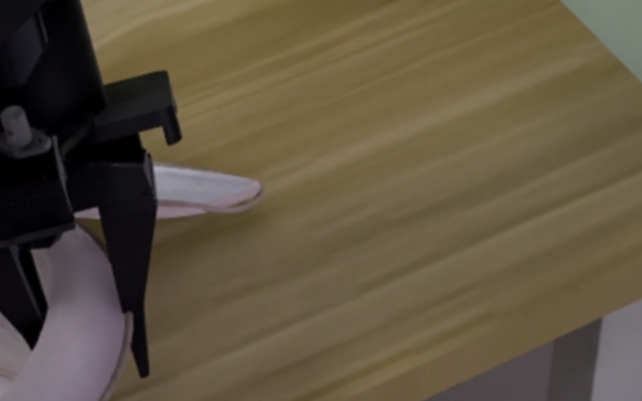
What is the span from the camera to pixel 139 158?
0.801m

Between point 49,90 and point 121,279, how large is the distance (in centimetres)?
7.3

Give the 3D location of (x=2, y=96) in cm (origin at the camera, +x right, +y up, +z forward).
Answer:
(-10.9, 3.6, 78.0)

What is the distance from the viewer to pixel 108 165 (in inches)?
31.02

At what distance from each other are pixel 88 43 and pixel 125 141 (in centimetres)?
4.8

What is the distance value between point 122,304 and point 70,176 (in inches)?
2.10

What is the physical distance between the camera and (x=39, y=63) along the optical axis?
78.0 cm

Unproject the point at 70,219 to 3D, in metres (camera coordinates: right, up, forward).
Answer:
(-0.079, -0.006, 0.722)

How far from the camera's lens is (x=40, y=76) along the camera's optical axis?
2.562 ft

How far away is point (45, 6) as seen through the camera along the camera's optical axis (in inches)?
30.67

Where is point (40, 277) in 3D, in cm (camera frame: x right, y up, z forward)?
(-10.6, -2.9, 86.6)

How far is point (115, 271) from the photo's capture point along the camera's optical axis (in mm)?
802

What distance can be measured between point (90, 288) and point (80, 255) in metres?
0.019

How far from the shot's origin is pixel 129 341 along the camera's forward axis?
2.631 feet

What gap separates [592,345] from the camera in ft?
3.721

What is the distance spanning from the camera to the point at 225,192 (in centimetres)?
98.7
